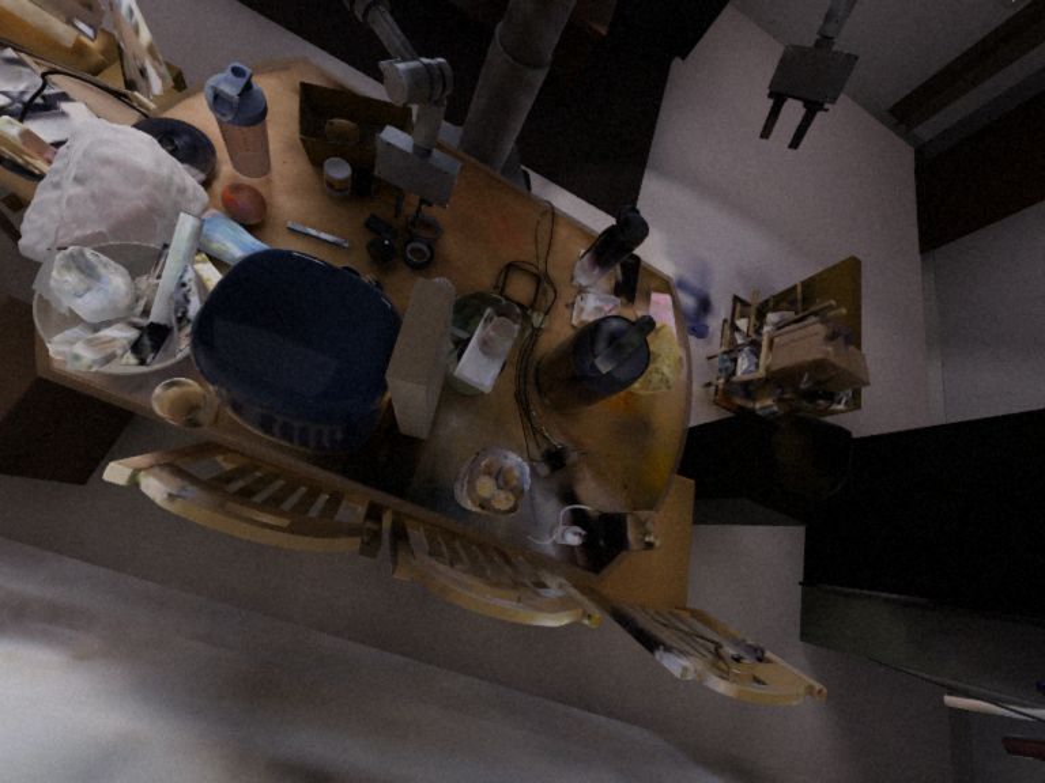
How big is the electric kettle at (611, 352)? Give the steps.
True span ≈ 28.2 cm
Edges: (541, 395), (655, 326)
Span in the image = sqrt((655 - 541)^2 + (395 - 326)^2) = 133 px
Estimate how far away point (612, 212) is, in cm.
227.1
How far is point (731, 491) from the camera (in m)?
1.46
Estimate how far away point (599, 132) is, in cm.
238.3
